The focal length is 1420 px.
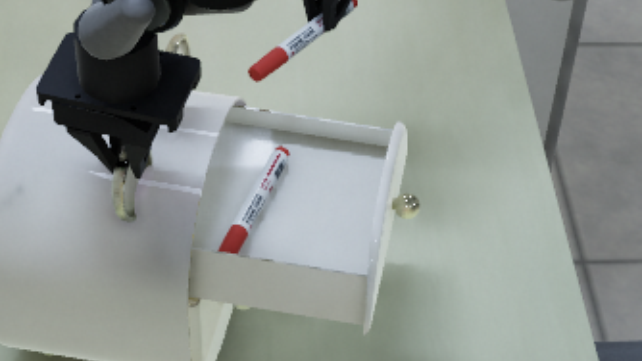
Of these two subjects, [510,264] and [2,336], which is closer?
[2,336]

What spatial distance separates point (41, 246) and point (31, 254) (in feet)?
0.035

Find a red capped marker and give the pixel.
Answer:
(306, 33)

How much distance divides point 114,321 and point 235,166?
0.570 feet

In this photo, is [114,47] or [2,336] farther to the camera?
[2,336]

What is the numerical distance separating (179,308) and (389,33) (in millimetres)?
607

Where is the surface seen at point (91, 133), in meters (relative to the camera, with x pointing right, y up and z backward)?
(-0.162, 0.033, -1.014)

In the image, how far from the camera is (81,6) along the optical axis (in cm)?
163.3

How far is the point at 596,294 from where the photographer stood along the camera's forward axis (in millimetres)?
2352

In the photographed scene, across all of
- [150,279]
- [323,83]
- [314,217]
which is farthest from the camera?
[323,83]

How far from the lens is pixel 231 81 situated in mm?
1550

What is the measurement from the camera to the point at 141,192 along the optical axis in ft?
3.628

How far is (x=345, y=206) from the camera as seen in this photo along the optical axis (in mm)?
1190

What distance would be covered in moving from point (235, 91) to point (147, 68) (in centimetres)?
55.9

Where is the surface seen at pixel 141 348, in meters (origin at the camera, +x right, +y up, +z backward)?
(-0.145, -0.136, -1.156)

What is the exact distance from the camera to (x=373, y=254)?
1.083 m

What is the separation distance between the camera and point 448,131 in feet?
4.946

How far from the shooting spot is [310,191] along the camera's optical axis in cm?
120.2
